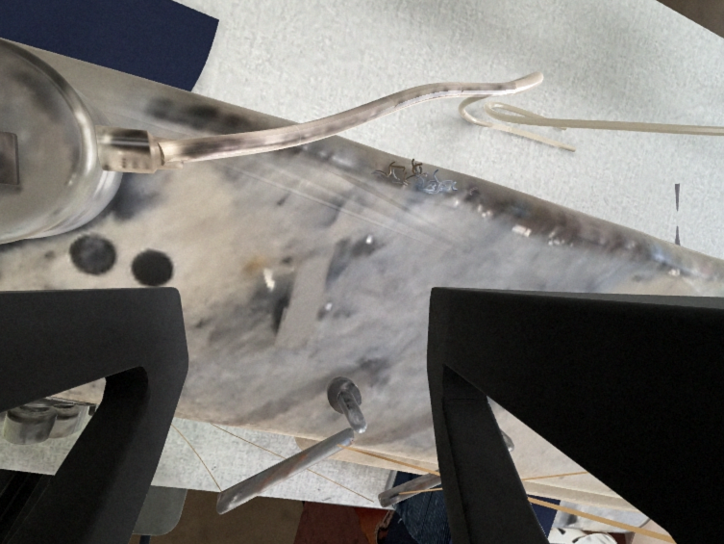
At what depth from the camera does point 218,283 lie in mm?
140

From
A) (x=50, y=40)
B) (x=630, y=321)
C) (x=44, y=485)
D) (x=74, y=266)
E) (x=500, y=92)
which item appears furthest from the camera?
(x=44, y=485)

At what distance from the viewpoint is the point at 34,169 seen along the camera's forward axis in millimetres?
93

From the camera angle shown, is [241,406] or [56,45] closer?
[241,406]

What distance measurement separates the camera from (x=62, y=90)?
93 millimetres

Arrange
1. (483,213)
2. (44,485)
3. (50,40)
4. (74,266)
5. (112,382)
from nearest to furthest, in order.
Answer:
(112,382)
(74,266)
(483,213)
(50,40)
(44,485)

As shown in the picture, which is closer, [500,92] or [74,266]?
[74,266]

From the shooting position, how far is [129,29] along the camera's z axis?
341mm

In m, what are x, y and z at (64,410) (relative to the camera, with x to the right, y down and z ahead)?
(-0.112, 0.052, 0.188)

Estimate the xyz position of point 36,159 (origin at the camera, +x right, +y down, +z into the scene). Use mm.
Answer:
(-61, -21, 93)

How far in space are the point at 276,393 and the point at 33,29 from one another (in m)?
0.32

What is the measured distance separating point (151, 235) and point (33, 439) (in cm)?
9.0

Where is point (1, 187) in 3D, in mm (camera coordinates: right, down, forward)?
(-66, -16, 92)

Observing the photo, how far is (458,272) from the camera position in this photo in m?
0.16

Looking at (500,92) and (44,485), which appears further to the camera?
(44,485)

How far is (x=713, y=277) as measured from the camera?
0.652 ft

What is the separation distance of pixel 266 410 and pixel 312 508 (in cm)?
68.0

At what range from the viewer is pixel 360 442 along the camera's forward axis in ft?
0.54

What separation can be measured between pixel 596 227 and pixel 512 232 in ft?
0.12

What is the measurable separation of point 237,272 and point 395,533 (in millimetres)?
670

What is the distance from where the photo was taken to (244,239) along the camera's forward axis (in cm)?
14.0

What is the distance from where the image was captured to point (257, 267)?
0.14 meters

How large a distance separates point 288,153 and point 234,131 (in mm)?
16
